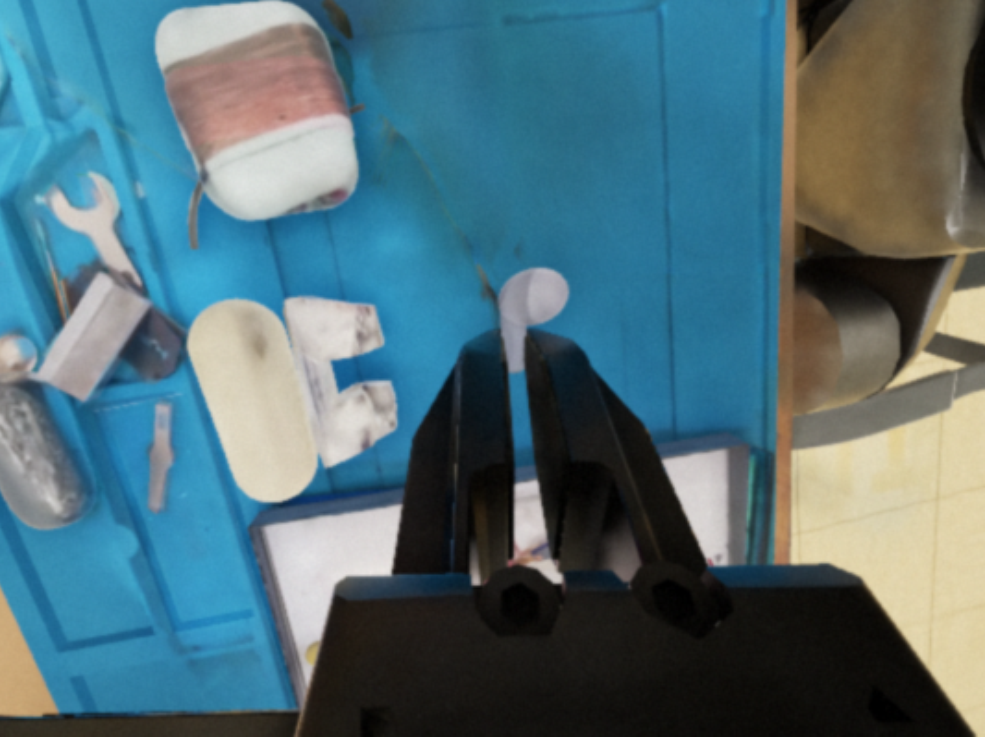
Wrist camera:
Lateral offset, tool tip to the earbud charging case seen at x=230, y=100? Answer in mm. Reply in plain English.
Probably 72 mm to the left.
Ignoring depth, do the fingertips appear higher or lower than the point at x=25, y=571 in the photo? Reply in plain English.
The fingertips are higher in the photo.
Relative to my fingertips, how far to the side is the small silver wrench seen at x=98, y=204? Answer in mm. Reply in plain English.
For the small silver wrench seen at x=98, y=204: 125 mm to the left.
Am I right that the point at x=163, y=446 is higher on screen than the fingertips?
No.
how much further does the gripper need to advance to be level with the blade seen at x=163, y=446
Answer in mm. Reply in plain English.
Roughly 13 mm ahead of the tips.
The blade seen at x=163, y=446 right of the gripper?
no
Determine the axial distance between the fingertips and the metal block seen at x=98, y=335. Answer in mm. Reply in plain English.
Close to 22 mm.
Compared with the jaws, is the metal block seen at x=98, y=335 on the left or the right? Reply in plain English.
Left, no doubt.
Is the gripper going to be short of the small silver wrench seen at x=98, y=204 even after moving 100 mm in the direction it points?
no
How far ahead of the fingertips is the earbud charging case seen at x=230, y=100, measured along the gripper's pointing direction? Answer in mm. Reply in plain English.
40 mm.
